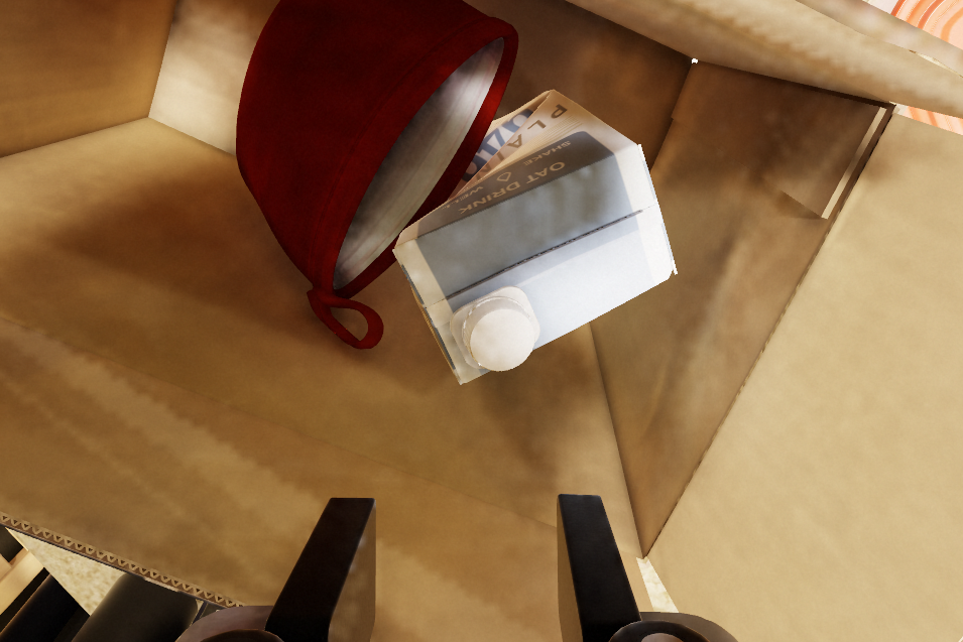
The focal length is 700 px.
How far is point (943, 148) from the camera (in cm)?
17.7
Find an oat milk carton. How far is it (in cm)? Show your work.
Pixel: (582, 245)
Opposite edges: (411, 288), (646, 164)
Span in pixels = sqrt((646 - 411)^2 + (288 - 164)^2) = 266 px
Real span ≈ 9.4 cm
Distance from the camera = focal length * real span / span in pixels = 700 * 9.4 / 266 = 24.7 cm
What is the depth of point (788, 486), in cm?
19.5
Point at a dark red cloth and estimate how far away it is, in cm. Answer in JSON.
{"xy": [391, 78], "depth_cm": 28.6}
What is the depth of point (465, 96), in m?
0.291
